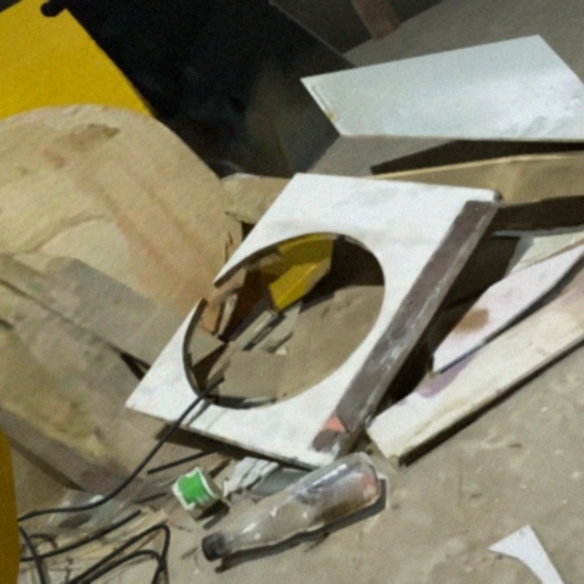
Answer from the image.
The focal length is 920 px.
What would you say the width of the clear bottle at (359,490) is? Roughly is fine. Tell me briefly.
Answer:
Somewhere near 5 cm.
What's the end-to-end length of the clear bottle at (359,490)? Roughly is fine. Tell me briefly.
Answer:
Around 23 cm, longest side.
